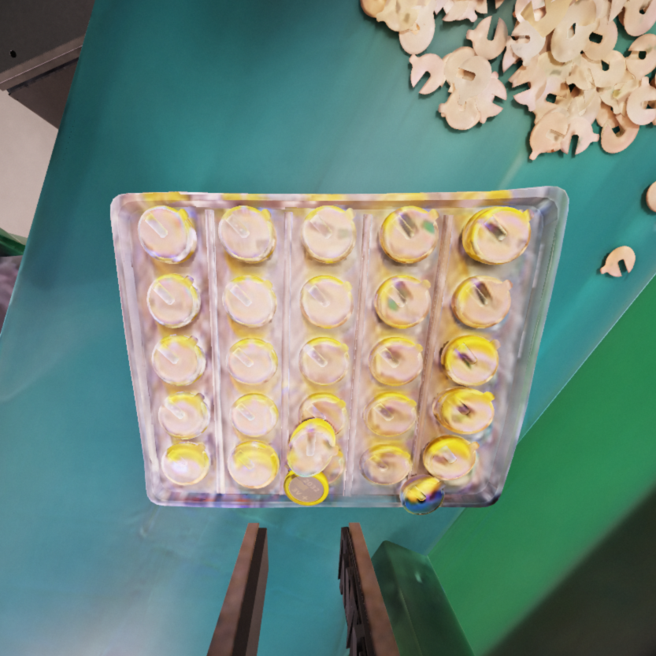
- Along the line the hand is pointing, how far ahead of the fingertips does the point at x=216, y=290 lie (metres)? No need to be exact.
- roughly 0.03 metres
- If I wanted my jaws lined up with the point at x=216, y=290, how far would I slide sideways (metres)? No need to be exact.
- left 0.04 metres
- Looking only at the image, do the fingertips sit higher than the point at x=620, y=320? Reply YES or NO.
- NO
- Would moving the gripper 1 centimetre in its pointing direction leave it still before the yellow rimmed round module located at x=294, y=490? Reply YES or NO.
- YES
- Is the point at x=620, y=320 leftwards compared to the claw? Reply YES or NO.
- NO
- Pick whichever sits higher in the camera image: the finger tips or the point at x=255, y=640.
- the finger tips
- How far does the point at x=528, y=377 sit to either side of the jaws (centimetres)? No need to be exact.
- right 9 centimetres
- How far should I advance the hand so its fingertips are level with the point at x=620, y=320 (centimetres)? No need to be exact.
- roughly 9 centimetres
